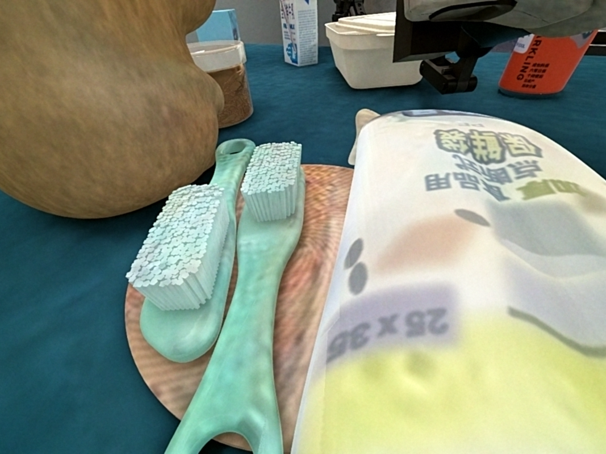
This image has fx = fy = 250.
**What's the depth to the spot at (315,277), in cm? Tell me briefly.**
That's 10.8 cm.

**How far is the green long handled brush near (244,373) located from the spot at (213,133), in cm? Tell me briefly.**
My estimate is 14.4 cm.

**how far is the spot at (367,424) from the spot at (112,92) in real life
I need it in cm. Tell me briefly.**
Roughly 15.0 cm in a straight line.

